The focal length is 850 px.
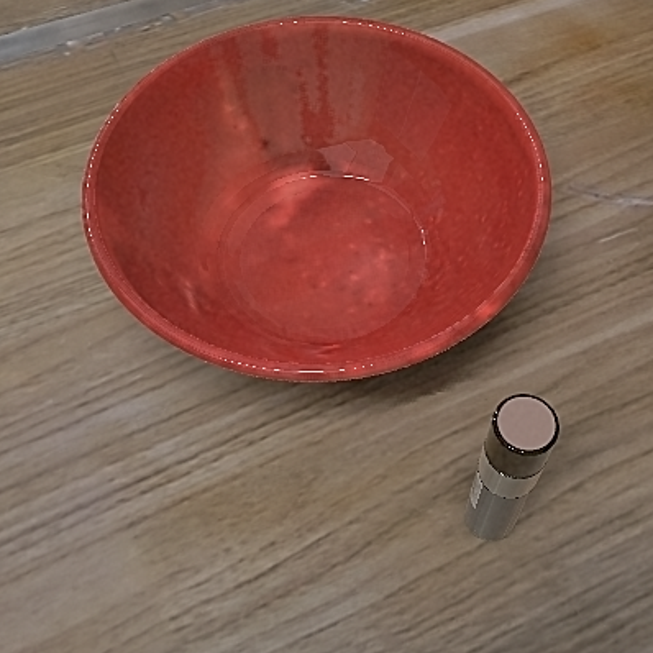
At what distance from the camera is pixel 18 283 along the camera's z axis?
34.3 centimetres

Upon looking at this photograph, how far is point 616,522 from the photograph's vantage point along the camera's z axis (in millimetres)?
285

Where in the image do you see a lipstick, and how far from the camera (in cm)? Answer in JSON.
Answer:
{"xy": [535, 420], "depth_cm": 22.2}

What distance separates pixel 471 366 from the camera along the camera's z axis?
1.040 ft

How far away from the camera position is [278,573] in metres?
0.28

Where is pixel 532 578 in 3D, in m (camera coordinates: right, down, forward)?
(0.067, 0.082, 0.277)

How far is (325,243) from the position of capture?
1.128ft

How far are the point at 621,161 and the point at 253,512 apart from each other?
218mm

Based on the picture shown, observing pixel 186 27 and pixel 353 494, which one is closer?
pixel 353 494

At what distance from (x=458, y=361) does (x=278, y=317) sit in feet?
0.23

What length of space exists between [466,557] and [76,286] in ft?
0.59

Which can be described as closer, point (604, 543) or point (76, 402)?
point (604, 543)

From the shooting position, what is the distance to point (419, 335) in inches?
11.72

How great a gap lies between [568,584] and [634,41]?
26.9 centimetres

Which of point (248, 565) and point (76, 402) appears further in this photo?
point (76, 402)

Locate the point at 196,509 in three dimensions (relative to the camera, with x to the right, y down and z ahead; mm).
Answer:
(-43, 61, 294)

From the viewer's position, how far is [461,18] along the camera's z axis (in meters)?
0.42

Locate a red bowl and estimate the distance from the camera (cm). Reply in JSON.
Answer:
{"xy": [332, 174], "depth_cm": 36.1}

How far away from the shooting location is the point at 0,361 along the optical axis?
12.81 inches
